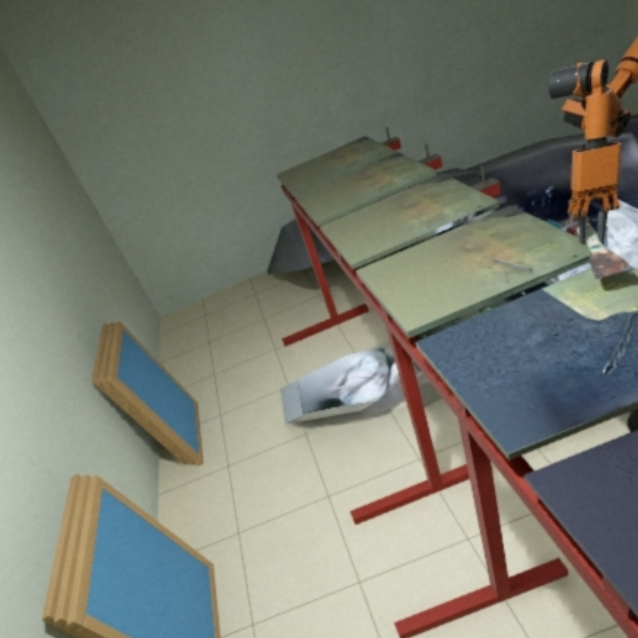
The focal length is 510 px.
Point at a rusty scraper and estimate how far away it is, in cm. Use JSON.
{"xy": [613, 263], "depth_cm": 109.2}
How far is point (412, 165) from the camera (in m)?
2.09
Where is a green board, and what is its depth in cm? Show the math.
Pixel: (448, 285)
Edge pixels: (381, 304), (560, 229)
Apparent span = sqrt((560 - 381)**2 + (304 - 229)**2) = 194 px
True span ~ 51.8 cm
Distance = focal length * true span / apparent span = 510 * 51.8 / 194 = 136.2 cm
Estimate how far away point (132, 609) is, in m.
1.42
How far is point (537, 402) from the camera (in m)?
0.94
